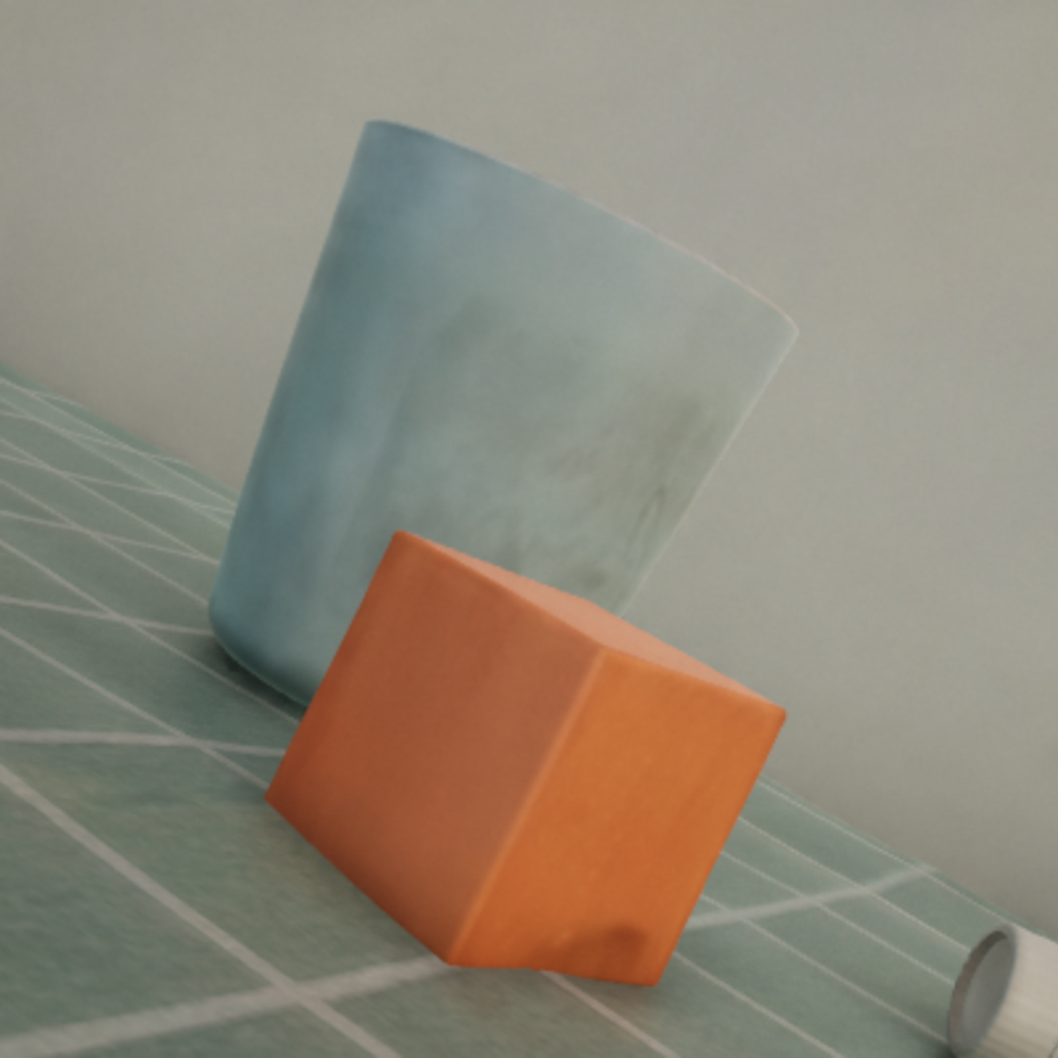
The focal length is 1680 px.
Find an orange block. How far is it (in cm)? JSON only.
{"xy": [453, 789], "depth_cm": 17.0}
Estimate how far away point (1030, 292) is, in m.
0.391
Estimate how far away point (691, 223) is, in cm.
43.0
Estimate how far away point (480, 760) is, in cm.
16.9
